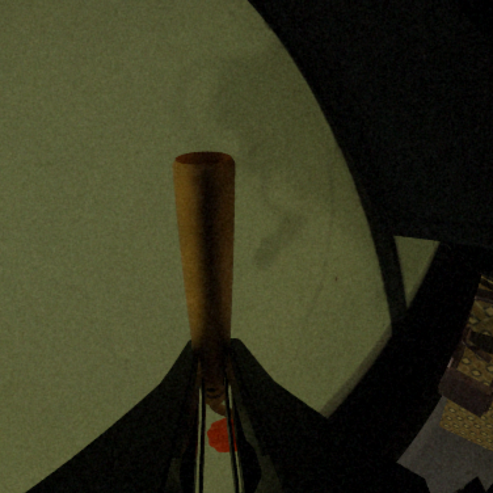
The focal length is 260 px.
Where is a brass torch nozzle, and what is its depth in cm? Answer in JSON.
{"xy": [211, 274], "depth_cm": 5.7}
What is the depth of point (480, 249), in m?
0.381
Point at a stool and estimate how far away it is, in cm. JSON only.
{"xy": [456, 387], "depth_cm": 57.0}
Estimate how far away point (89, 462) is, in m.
0.030
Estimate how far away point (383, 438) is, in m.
0.312
